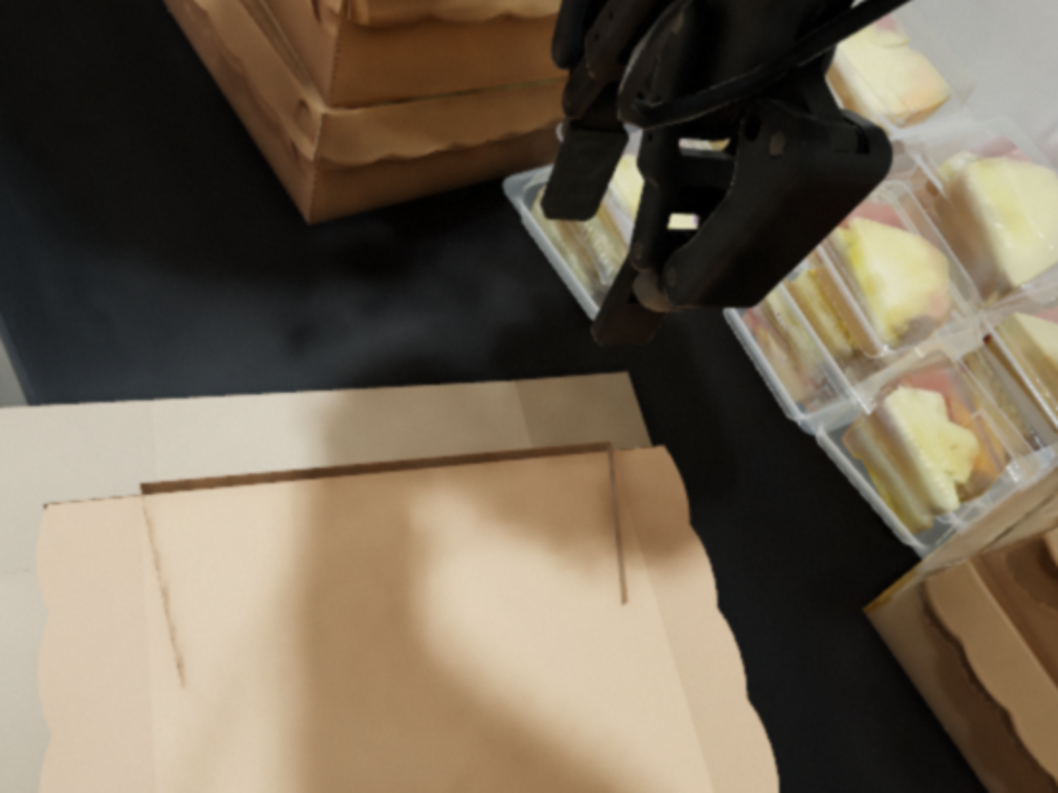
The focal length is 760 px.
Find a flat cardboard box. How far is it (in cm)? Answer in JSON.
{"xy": [412, 665], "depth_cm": 30.5}
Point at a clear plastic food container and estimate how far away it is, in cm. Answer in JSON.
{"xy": [955, 441], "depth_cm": 47.3}
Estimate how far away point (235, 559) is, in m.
0.301
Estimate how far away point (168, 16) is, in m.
0.522
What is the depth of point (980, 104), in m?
0.542
